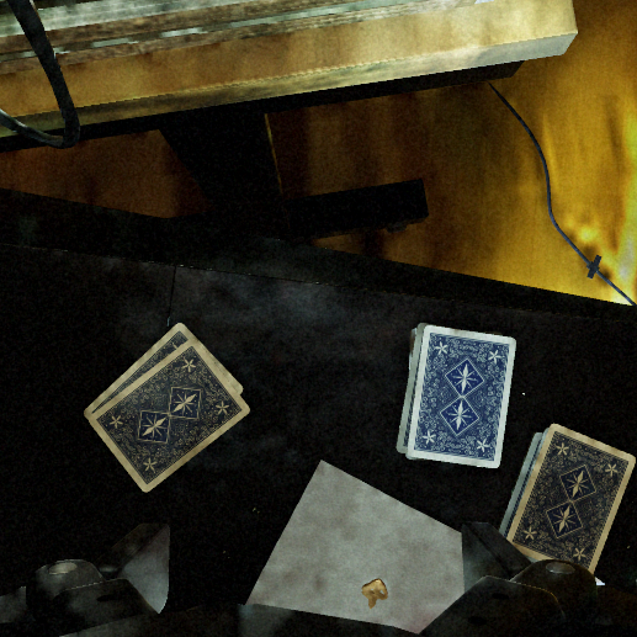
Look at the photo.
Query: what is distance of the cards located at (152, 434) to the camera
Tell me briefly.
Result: The cards located at (152, 434) is at a depth of 0.358 m.
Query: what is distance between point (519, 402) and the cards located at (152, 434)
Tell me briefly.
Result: The distance separating point (519, 402) and the cards located at (152, 434) is roughly 0.250 m.
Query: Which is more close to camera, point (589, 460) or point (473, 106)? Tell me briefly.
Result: Of point (589, 460) and point (473, 106), the shallower in depth is point (589, 460).
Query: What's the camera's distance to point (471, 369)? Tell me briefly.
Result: From where the picture was taken, point (471, 369) is about 0.360 m away.
